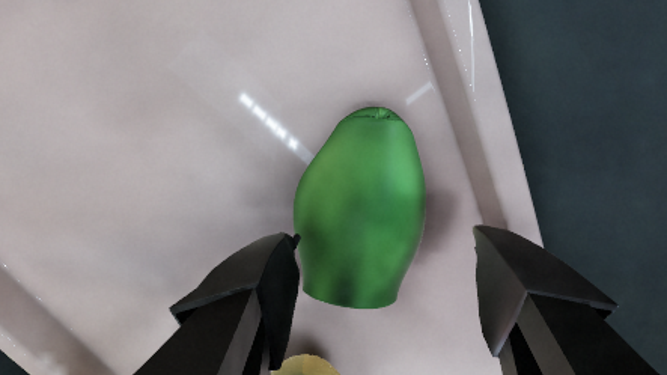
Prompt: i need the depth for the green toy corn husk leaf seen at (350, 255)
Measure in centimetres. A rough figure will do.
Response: 12 centimetres

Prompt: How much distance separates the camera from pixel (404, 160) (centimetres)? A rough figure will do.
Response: 11 centimetres

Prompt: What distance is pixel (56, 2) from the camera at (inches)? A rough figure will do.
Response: 4 inches

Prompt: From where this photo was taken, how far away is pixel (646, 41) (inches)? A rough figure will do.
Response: 4 inches

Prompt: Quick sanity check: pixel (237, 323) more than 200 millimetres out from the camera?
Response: no

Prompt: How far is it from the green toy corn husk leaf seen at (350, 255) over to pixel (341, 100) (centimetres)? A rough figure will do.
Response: 4 centimetres

